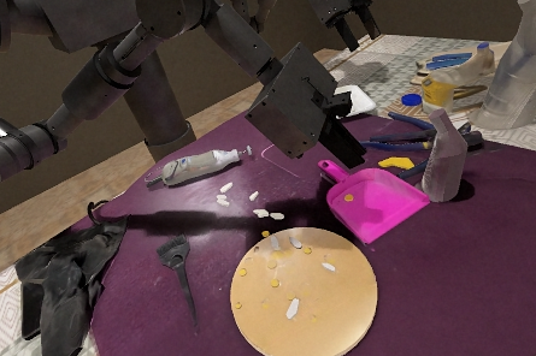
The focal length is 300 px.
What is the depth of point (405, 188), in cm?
51.7
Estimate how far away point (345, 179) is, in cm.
55.0
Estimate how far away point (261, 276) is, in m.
0.459
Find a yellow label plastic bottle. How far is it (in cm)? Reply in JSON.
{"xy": [441, 93], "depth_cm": 63.3}
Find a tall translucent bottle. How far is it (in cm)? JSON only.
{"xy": [518, 76], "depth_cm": 55.2}
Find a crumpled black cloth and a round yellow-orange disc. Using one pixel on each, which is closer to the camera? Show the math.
Crumpled black cloth: pixel (62, 328), depth ≈ 47.1 cm
Round yellow-orange disc: pixel (342, 324), depth ≈ 37.8 cm
Depths: 37.8 < 47.1
Closer: round yellow-orange disc
